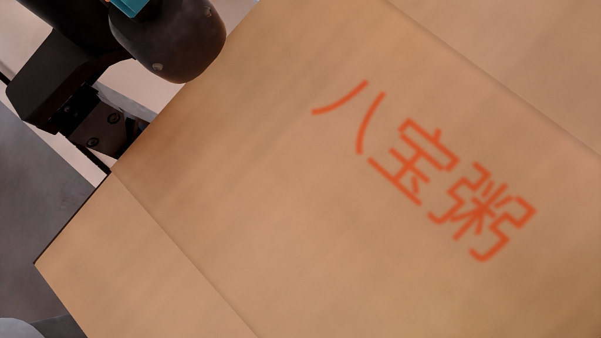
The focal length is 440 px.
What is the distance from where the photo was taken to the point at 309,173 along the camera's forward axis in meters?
0.185

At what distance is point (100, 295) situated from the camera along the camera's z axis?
20.1 cm

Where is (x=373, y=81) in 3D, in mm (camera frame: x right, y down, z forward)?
(31, -37, 185)

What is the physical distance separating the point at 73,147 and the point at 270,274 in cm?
34.5

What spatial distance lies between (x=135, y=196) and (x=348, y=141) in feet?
0.336

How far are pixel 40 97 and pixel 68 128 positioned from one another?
0.059 ft

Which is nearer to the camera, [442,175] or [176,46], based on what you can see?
[176,46]

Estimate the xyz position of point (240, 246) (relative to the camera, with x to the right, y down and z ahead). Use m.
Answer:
(-0.026, 0.033, 0.187)

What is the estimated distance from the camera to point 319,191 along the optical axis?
183 millimetres

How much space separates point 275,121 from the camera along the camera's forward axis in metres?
0.192

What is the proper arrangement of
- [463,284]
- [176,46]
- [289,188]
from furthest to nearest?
[289,188] → [463,284] → [176,46]

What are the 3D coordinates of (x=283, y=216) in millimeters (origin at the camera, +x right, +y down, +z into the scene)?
(-7, 20, 185)

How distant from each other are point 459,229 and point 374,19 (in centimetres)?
9.5

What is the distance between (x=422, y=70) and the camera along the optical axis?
181mm

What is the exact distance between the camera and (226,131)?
0.647ft

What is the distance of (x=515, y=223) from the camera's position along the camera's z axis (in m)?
0.163

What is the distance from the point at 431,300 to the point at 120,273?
0.450 ft

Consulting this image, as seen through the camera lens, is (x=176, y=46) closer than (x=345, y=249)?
Yes

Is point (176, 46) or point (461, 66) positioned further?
point (461, 66)

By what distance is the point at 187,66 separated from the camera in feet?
0.448

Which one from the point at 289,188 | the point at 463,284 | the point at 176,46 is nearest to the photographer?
the point at 176,46

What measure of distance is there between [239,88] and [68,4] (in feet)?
0.245

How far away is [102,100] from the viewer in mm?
191
